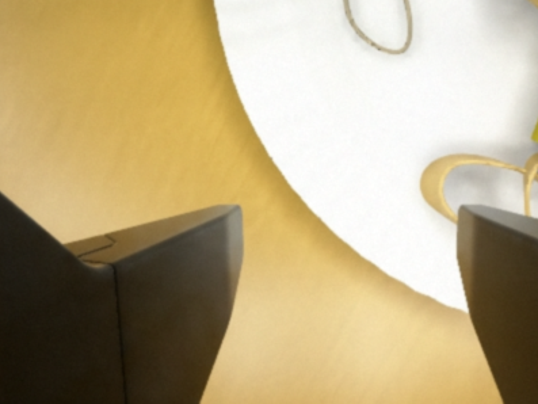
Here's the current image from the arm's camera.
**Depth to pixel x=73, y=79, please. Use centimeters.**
Depth: 20.0 cm.

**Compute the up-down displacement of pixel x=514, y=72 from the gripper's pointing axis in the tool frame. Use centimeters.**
Should be 2.2 cm up.

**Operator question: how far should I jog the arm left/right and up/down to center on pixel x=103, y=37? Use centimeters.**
Roughly 7.8 cm left and 3.3 cm up.

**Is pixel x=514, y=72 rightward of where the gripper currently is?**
yep

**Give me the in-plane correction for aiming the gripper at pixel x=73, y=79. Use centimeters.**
Approximately 8.8 cm left and 2.0 cm up.

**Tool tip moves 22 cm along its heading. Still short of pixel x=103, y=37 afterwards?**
nope

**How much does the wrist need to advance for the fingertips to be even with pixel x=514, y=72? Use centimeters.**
Roughly 8.3 cm ahead of the tips.

